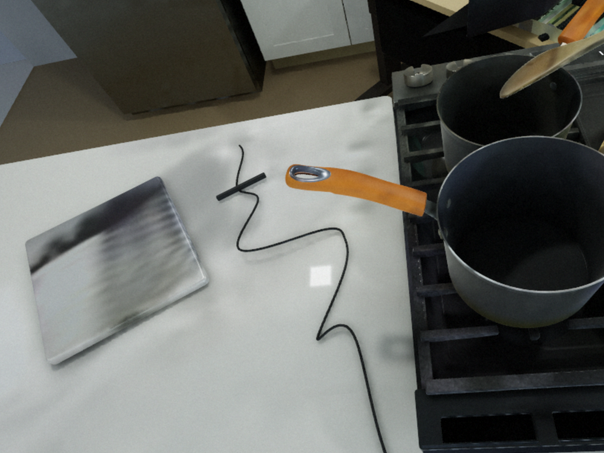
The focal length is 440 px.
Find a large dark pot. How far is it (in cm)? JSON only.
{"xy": [562, 203], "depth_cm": 52.9}
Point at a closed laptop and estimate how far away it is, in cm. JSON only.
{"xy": [115, 247], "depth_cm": 72.2}
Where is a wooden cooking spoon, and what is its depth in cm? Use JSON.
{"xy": [533, 72], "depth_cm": 51.4}
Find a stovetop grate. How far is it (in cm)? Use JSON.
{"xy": [480, 382], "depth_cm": 48.6}
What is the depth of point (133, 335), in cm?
64.7
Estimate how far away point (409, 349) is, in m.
0.554
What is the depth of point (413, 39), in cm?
139.8
